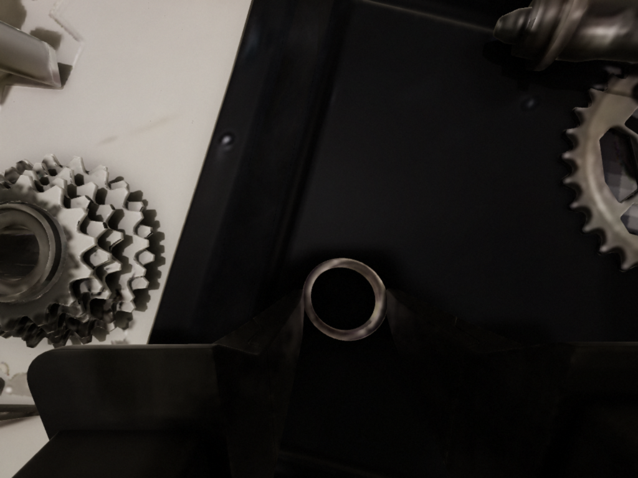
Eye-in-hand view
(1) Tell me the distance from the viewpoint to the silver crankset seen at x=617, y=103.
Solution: 12.5cm
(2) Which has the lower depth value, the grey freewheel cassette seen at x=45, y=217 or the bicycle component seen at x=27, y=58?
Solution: the grey freewheel cassette
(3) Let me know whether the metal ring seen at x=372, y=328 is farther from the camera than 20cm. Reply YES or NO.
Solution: NO
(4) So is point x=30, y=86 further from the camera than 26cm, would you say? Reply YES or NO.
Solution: NO
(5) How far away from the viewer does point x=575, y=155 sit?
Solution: 12.4cm
